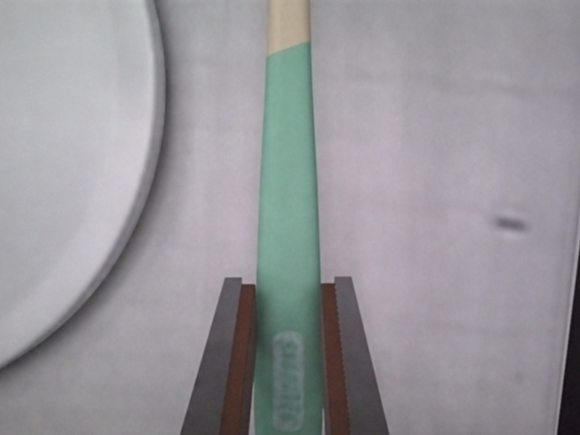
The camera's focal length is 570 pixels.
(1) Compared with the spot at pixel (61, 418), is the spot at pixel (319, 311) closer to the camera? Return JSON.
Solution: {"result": true}
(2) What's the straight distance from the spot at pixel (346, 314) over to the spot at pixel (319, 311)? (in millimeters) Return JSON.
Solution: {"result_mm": 17}
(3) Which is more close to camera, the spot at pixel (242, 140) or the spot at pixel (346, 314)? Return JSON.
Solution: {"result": "spot at pixel (346, 314)"}
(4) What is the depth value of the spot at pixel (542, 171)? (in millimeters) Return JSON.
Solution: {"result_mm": 182}
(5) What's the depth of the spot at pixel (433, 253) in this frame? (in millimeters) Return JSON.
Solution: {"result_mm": 185}
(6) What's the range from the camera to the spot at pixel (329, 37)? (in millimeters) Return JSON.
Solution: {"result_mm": 179}
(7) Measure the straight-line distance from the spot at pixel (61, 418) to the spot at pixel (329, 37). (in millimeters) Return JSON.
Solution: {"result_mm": 153}
